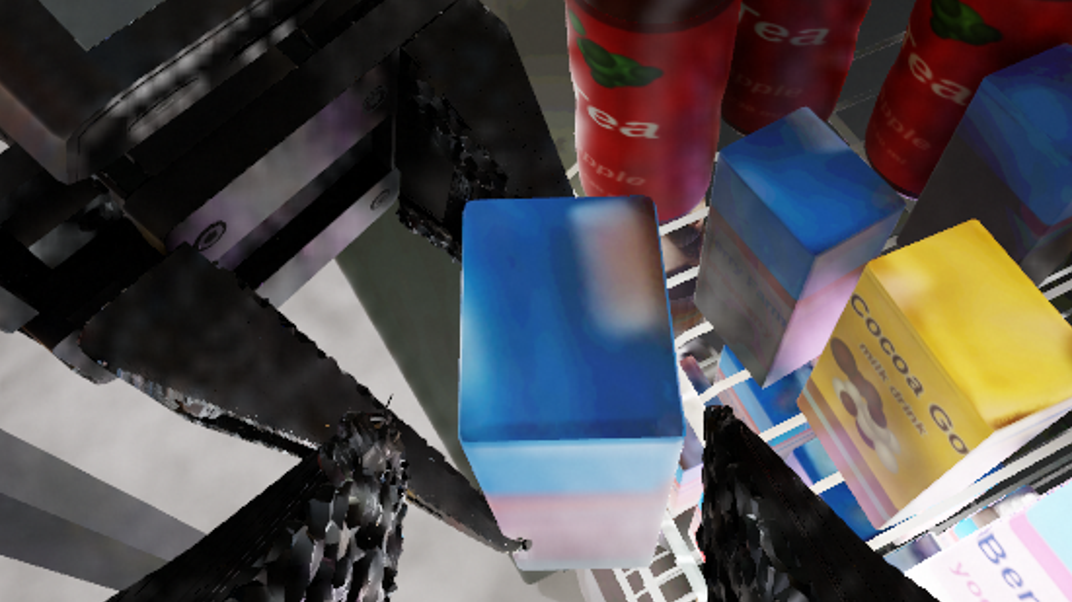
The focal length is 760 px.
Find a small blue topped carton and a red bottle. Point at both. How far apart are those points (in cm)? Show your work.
Small blue topped carton: at (552, 400), depth: about 9.8 cm
Red bottle: at (687, 10), depth: about 20.0 cm
Gap in the image plane: about 9.4 cm
Depth gap = 20.0 - 9.8 = 10.2 cm
Straight-line distance = sqrt(gap in the image plane^2 + depth gap^2) = sqrt(9.4^2 + 10.2^2) = 13.9 cm
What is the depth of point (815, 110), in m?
0.284
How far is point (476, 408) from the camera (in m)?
0.097
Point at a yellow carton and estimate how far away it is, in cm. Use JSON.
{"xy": [977, 330], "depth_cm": 16.5}
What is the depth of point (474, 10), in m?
0.138
